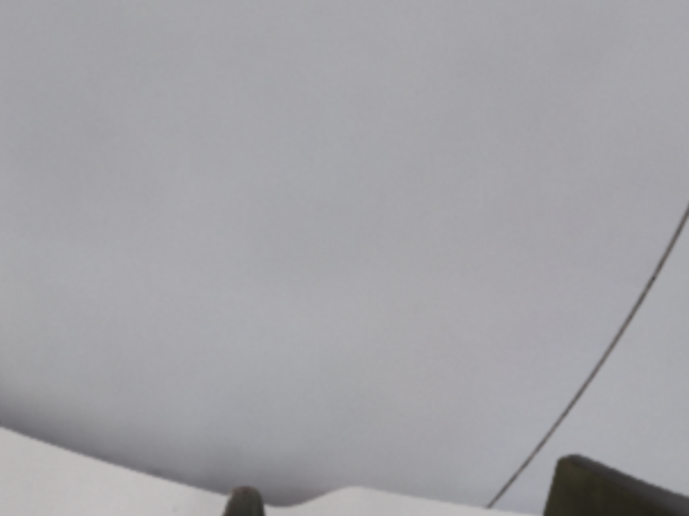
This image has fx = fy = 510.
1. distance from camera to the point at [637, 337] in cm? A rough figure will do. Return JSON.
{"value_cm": 25}
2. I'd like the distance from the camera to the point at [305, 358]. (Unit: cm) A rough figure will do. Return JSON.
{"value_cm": 28}
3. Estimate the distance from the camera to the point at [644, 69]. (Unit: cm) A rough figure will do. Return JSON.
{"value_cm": 18}
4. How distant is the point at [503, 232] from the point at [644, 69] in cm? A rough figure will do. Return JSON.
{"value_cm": 10}
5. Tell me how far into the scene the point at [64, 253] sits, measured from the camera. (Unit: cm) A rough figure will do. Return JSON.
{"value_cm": 25}
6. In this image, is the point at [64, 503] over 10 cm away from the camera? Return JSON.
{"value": true}
